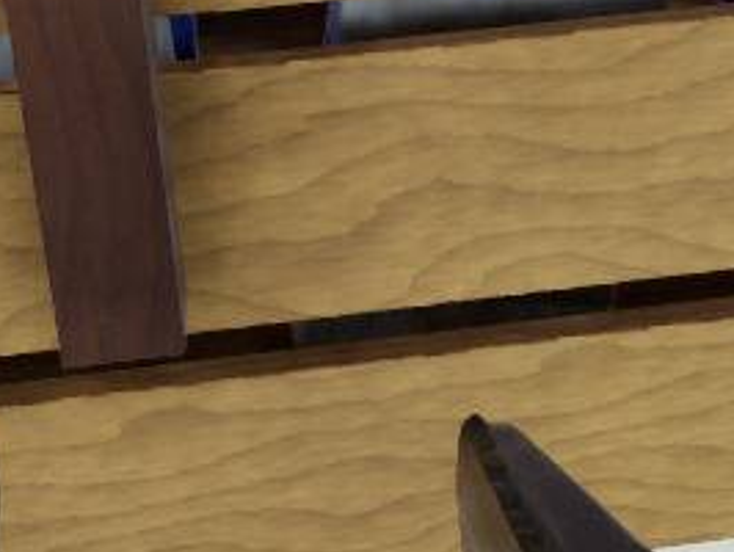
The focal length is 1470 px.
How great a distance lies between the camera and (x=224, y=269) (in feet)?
0.70

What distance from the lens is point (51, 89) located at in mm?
178

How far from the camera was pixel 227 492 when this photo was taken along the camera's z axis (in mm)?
226

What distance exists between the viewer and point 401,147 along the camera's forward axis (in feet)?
0.69

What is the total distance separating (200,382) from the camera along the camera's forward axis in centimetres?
21.9

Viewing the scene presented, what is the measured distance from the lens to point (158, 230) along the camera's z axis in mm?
186

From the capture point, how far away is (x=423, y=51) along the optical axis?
0.20 meters

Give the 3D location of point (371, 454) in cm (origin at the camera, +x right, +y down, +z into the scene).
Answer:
(0.1, 2.7, 22.6)

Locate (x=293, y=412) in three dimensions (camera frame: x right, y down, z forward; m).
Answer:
(-0.011, 0.020, 0.222)

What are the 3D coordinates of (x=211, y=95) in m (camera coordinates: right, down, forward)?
(-0.022, -0.025, 0.203)

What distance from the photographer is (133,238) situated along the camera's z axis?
18.6cm

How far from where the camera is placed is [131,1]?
0.17 m
